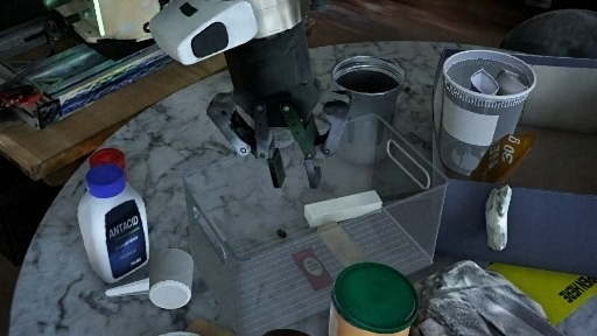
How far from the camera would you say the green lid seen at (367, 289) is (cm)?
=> 73.7
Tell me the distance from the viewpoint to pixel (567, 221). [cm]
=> 80.0
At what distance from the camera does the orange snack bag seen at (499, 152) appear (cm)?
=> 88.1
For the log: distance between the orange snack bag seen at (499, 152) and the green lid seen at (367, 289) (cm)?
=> 26.5
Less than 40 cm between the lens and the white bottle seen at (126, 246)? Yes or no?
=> No
